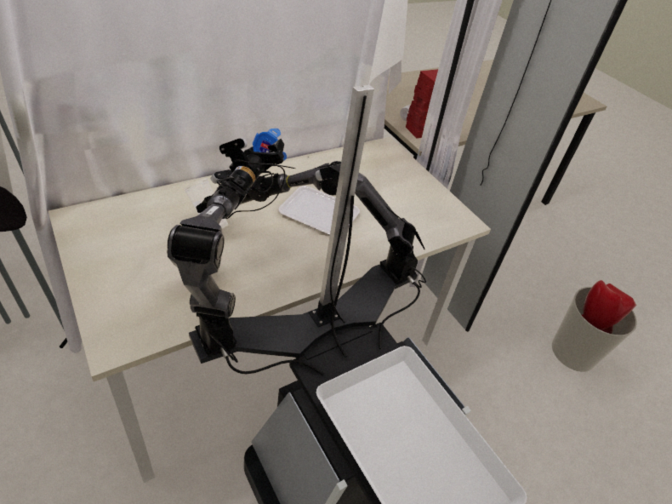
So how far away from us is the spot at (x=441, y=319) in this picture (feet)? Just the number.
7.4

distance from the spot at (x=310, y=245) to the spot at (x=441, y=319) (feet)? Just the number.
2.8

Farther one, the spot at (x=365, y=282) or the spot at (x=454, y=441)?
spot at (x=365, y=282)

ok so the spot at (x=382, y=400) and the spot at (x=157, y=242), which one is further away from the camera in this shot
spot at (x=157, y=242)

